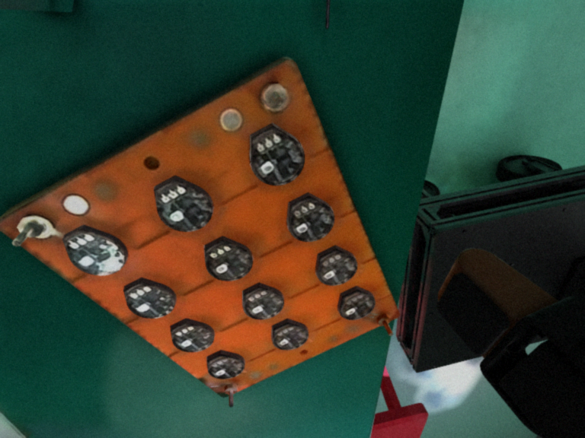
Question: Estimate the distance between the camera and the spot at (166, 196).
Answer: Approximately 14.8 cm.

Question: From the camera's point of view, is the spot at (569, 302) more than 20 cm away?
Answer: nope

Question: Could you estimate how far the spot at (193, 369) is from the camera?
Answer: Its depth is about 22.1 cm.

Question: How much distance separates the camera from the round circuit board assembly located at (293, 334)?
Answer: 21.7 cm, roughly.

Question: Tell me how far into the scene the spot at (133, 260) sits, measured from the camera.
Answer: The depth is 16.6 cm.

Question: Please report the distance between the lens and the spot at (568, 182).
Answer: The spot at (568, 182) sits about 80.4 cm away.

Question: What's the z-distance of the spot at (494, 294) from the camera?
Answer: 10.0 cm from the camera.

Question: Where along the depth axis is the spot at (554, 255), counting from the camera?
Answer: 78.4 cm.

